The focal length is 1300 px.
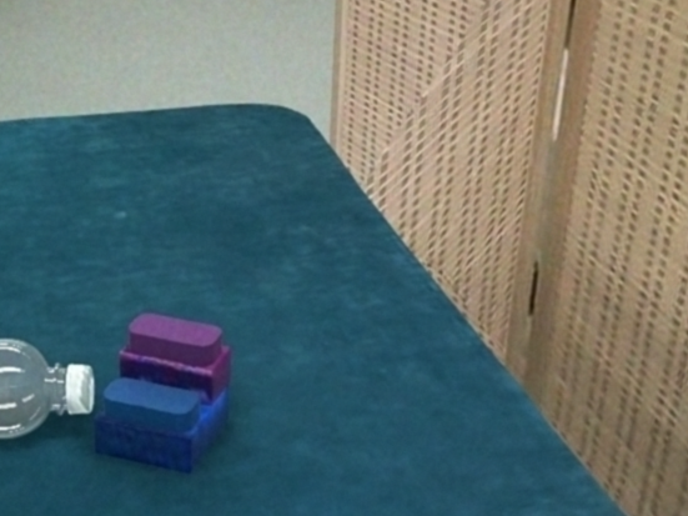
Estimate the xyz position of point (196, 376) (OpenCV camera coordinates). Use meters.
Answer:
(-0.090, 0.072, 0.794)

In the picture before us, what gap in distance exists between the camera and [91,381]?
0.811 m

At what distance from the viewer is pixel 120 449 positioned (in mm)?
792

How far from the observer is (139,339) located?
2.619 feet

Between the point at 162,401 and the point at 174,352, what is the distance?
3.2 centimetres

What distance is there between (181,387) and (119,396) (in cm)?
3.9

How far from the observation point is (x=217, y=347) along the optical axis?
0.799 meters

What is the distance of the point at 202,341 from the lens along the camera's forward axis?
0.791 meters

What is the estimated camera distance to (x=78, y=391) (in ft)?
2.599

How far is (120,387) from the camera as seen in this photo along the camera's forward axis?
0.793 meters

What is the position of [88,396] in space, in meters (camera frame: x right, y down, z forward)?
(-0.156, 0.084, 0.795)

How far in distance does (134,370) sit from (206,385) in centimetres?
4.8

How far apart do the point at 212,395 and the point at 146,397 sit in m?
0.040

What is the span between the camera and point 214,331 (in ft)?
2.631

